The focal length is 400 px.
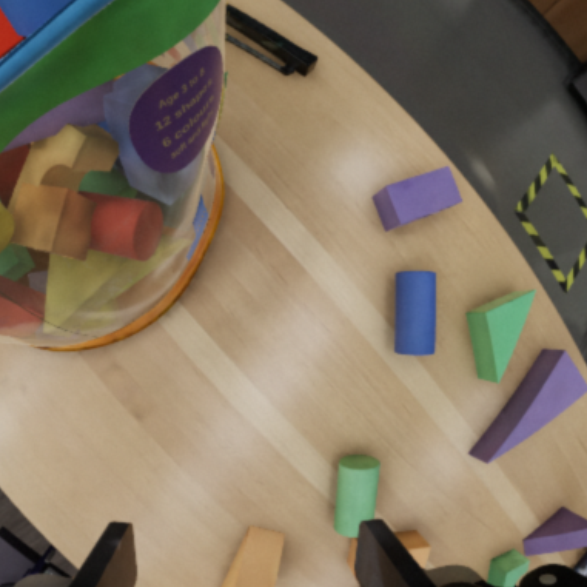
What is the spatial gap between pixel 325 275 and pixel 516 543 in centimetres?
44.3

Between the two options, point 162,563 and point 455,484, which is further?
point 455,484

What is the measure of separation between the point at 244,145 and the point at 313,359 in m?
0.21

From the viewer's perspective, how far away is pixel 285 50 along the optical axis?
353mm

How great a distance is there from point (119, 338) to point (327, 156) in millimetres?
262

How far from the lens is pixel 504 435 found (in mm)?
365

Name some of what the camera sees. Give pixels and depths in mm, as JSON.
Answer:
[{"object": "blue cylinder", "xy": [412, 339], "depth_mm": 345}, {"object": "small purple block", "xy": [389, 202], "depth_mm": 351}, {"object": "short green cylinder", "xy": [350, 486], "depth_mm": 332}, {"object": "purple triangle", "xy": [561, 390], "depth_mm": 372}, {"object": "green triangle", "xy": [512, 310], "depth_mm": 364}]

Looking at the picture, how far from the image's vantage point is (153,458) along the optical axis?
1.108ft

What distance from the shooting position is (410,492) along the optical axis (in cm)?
37.9

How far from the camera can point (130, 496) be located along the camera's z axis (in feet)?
1.09

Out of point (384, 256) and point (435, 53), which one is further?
point (435, 53)

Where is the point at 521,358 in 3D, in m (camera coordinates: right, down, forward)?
(0.263, 0.076, 0.407)

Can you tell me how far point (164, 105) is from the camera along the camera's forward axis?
13.1 centimetres

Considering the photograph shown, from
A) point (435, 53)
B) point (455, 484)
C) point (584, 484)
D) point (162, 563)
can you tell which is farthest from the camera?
point (435, 53)

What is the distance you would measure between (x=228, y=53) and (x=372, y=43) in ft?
4.80

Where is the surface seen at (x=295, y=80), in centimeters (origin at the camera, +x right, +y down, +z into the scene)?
(0.7, -21.9, 37.5)

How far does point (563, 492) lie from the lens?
41.8 centimetres

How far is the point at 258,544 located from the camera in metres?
0.34
